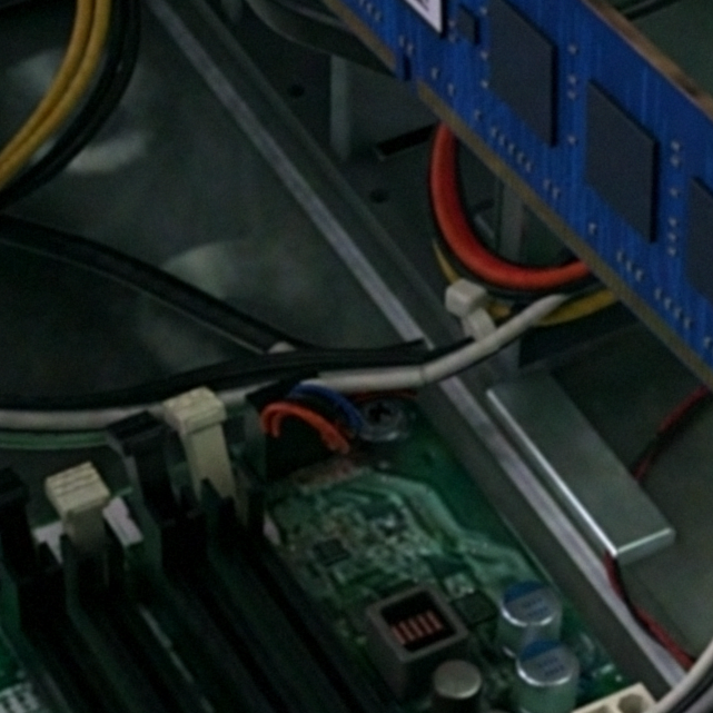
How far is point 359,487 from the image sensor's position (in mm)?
475

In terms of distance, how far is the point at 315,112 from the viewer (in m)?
0.531

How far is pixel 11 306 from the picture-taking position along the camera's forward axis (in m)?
0.510

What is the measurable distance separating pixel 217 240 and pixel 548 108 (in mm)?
208

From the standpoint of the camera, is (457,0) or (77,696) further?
(77,696)

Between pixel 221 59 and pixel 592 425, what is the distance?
93 mm

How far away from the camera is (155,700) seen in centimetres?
44.2

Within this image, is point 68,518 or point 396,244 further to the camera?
point 396,244

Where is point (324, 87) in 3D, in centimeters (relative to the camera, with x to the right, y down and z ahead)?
(-0.5, -4.1, 53.5)

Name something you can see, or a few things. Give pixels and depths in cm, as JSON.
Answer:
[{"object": "ram module", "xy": [496, 69], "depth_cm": 32.2}]

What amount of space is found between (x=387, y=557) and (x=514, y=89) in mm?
155

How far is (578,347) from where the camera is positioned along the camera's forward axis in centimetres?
49.9

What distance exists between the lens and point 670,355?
1.640ft

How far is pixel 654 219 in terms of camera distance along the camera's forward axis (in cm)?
30.7

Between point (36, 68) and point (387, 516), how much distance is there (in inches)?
4.49

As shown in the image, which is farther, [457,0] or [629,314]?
[629,314]

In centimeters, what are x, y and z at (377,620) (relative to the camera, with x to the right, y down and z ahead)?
(0.3, 3.4, 44.8)

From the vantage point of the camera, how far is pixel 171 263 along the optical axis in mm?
517
